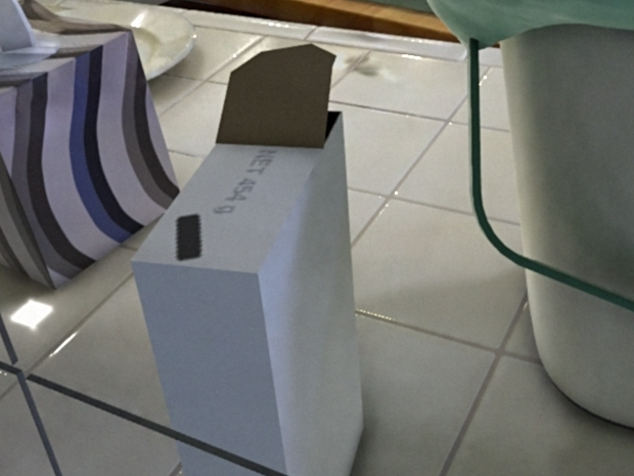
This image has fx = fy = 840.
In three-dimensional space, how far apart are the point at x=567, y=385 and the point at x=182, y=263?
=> 232mm
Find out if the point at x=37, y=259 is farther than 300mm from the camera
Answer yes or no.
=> yes
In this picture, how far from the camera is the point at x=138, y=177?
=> 539mm
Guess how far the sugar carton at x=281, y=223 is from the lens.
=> 249mm
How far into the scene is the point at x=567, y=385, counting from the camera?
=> 398mm
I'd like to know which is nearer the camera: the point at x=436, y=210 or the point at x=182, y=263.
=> the point at x=182, y=263
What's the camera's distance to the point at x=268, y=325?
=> 245mm
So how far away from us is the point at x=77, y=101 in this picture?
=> 483mm
